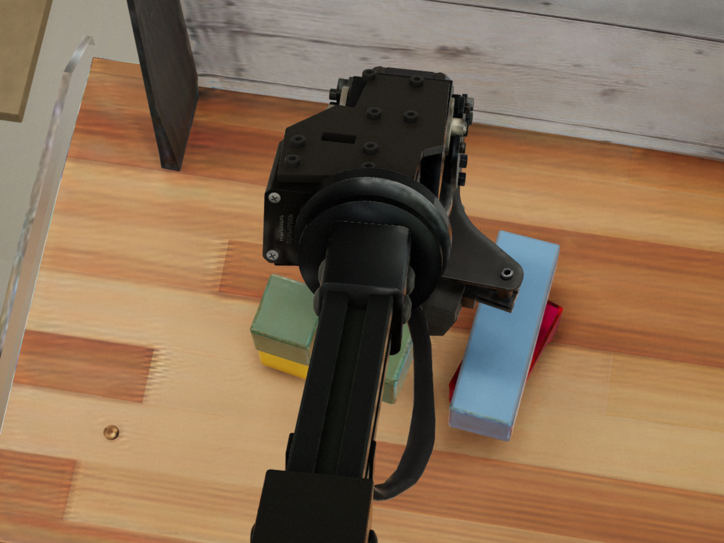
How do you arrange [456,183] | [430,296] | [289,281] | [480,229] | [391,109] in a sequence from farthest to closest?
1. [480,229]
2. [289,281]
3. [430,296]
4. [456,183]
5. [391,109]

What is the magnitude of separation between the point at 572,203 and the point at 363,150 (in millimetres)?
347

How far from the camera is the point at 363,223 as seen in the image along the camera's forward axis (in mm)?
581

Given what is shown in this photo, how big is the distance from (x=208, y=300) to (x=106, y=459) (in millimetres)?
92

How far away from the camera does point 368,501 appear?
481 mm

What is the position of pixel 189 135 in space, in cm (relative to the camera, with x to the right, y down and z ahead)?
(-8.7, -6.8, 95.5)

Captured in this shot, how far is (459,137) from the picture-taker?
0.651 m

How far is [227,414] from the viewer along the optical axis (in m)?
0.903

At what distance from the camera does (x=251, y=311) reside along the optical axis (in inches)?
36.26

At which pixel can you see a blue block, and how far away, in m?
(496,351), 0.848 m

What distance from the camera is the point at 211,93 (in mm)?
962

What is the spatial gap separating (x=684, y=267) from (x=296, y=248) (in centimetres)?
37.0

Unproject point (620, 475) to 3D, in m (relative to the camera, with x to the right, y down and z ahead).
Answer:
(0.121, 0.096, 0.887)

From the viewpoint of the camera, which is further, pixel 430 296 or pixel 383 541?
pixel 383 541

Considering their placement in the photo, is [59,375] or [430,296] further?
[59,375]

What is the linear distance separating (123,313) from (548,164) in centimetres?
22.2

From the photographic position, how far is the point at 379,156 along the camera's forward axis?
604 millimetres

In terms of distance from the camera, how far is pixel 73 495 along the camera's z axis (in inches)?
35.10
